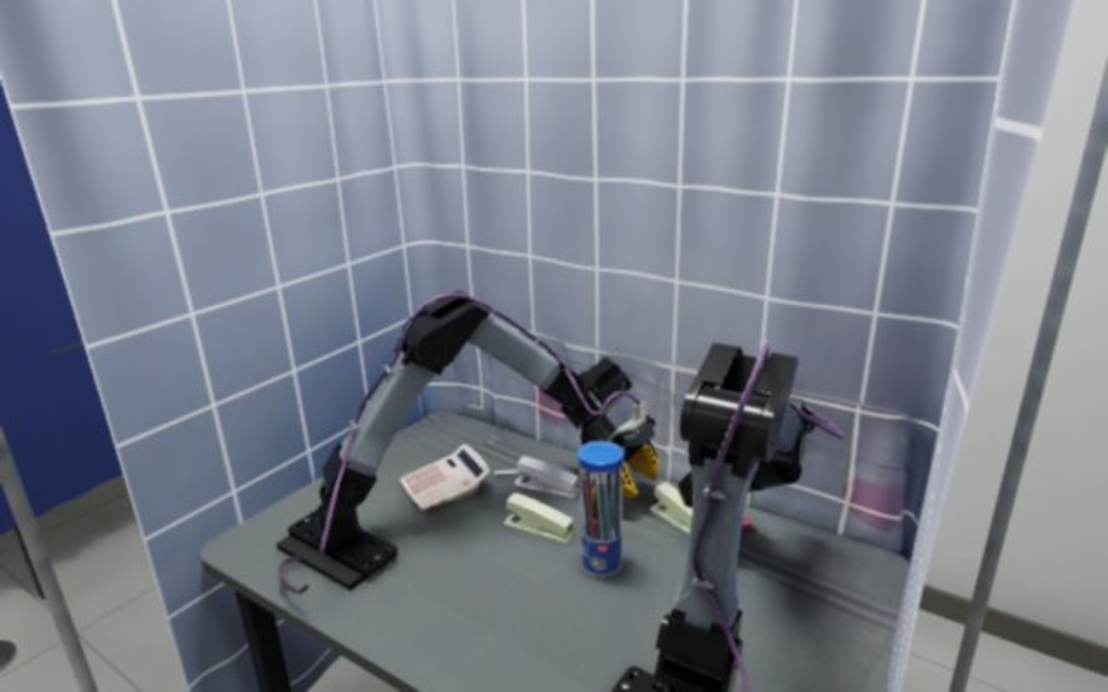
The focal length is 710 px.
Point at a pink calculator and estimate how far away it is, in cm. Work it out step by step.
Pixel: (466, 469)
Edges: (412, 498), (484, 460)
Size in pixels = sqrt((484 - 412)**2 + (498 - 460)**2) = 81 px
Real size ~ 14.7 cm
Depth = focal length * real size / size in pixels = 710 * 14.7 / 81 = 128.9 cm
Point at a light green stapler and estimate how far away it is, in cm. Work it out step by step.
Pixel: (523, 511)
Edges: (505, 507), (572, 529)
Size in pixels = sqrt((572 - 505)**2 + (529 - 507)**2) = 71 px
Real size ~ 11.9 cm
Depth = focal length * real size / size in pixels = 710 * 11.9 / 71 = 119.0 cm
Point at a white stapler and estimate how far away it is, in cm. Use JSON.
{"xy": [553, 480], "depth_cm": 129.0}
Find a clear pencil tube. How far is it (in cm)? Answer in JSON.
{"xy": [608, 554], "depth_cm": 107.7}
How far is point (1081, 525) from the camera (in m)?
1.72
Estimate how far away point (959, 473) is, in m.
1.84
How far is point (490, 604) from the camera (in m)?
1.05
